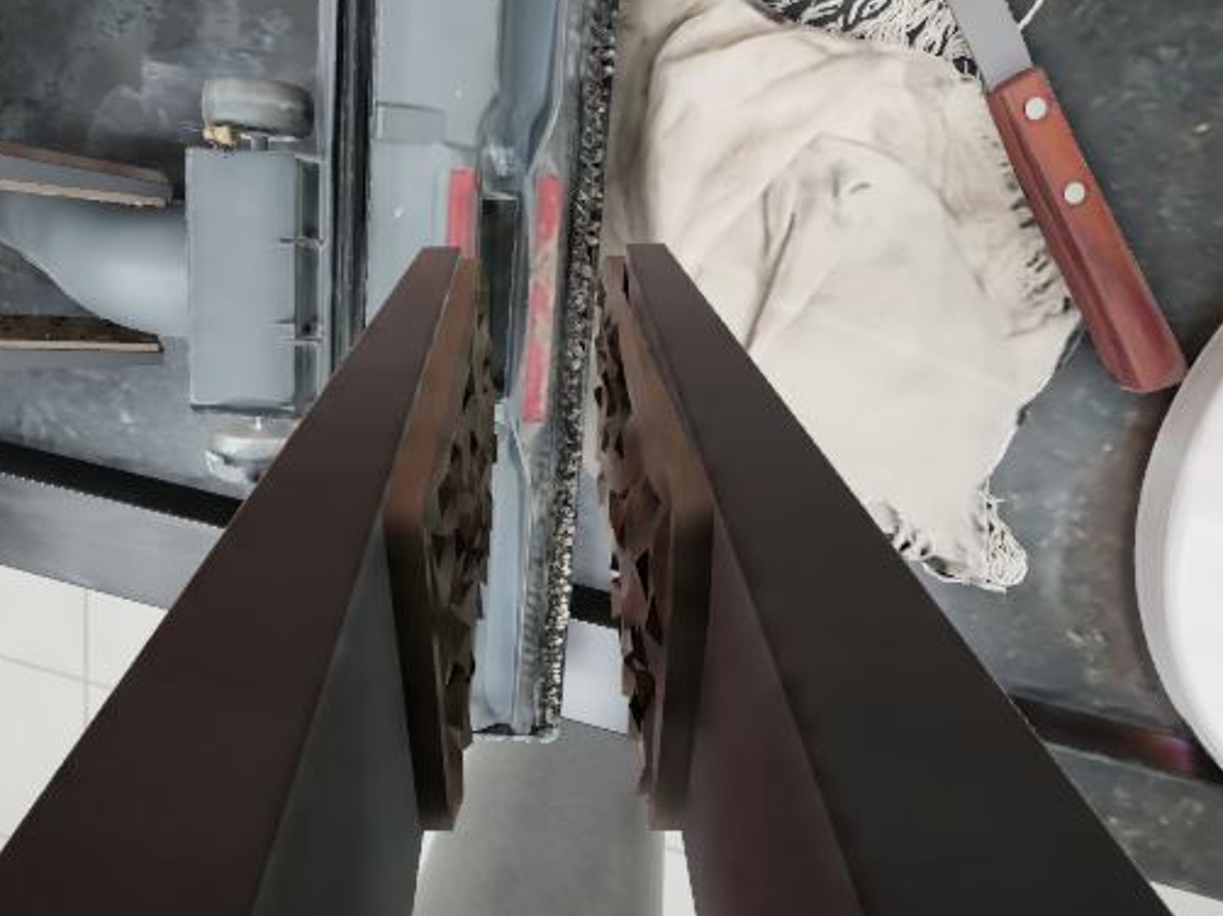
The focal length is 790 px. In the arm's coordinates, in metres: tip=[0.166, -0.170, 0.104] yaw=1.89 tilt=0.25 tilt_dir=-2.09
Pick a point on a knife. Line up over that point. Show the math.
Knife: at (1068, 205)
Going straight down, the gripper lands at: (631, 238)
Offset right in the picture: about 0.116 m
Offset up in the picture: about 0.008 m
Picture right, in the arm's axes = (cos(yaw), sin(yaw)) = (cos(1.89), sin(1.89)) = (-0.314, 0.949)
Picture up, in the arm's axes = (-sin(yaw), cos(yaw)) = (-0.949, -0.314)
Move = offset right * picture right + offset up * picture up = 0.116 * (-0.314, 0.949) + 0.008 * (-0.949, -0.314) = (-0.044, 0.108) m
Goal = tip + move = (0.166, -0.170) + (-0.044, 0.108) = (0.122, -0.062) m
Distance to move = sqrt((-0.044)^2 + 0.108^2) = 0.117 m
Lined up to begin with (within 0.02 m)? 0.117 >= 0.02, so no
